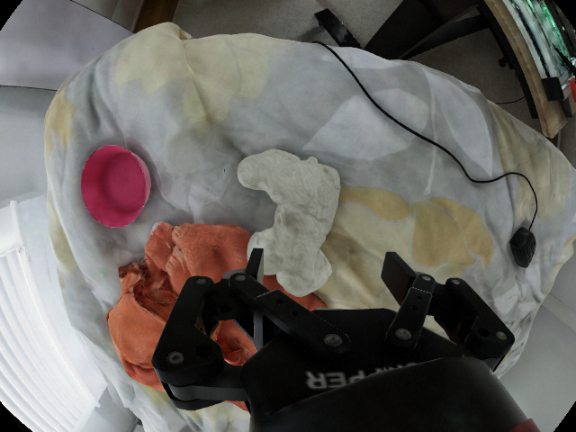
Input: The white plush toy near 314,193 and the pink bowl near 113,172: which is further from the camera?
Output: pink bowl
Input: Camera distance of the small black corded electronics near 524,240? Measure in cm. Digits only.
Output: 31.5
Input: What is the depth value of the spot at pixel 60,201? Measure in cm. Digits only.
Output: 25.4
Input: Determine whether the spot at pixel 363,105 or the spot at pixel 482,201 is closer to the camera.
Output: spot at pixel 363,105
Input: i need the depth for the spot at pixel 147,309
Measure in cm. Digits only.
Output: 27.1
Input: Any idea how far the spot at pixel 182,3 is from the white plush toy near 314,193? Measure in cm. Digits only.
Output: 128.4
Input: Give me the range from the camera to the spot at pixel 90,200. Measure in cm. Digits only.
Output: 27.2
